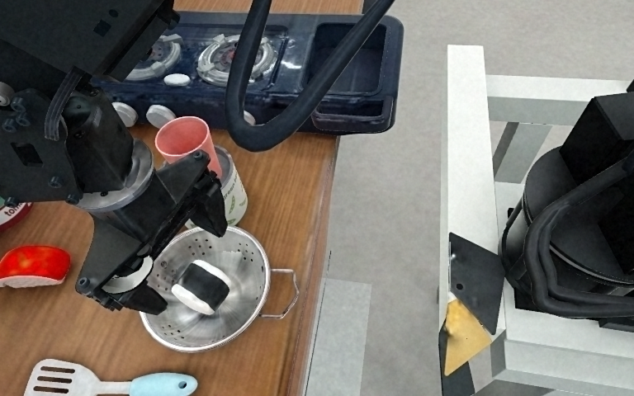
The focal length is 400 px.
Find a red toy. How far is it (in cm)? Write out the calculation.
Position in the image: (51, 270)
Edge pixels: (35, 245), (35, 286)
Apparent span = 286 - 245 = 41 px
Real span: about 3.6 cm
Distance = focal length * real span / apparent span = 400 * 3.6 / 41 = 35.1 cm
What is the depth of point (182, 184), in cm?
22.9
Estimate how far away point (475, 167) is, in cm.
36.7
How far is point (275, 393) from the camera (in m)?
0.283
